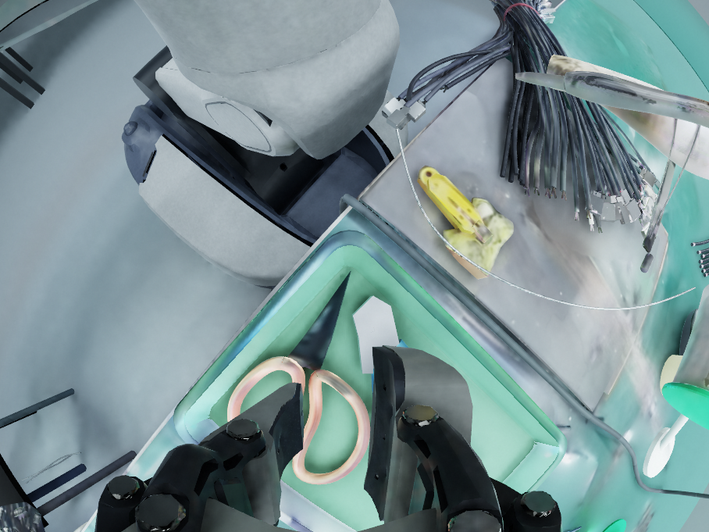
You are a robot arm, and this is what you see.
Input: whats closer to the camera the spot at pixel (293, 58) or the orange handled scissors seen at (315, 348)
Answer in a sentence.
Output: Of the spot at pixel (293, 58) and the orange handled scissors seen at (315, 348), the lower depth value goes to the orange handled scissors seen at (315, 348).
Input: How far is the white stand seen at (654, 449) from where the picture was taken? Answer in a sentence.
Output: The camera's distance to the white stand seen at (654, 449) comes out to 18 cm.
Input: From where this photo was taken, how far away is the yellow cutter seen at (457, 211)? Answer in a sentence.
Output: In this image, the depth of the yellow cutter seen at (457, 211) is roughly 18 cm.
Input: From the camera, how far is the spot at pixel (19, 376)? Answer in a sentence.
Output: From the lens, the spot at pixel (19, 376) is about 79 cm away.
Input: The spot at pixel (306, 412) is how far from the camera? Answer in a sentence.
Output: Along the camera's viewing axis, the spot at pixel (306, 412) is 17 cm out.
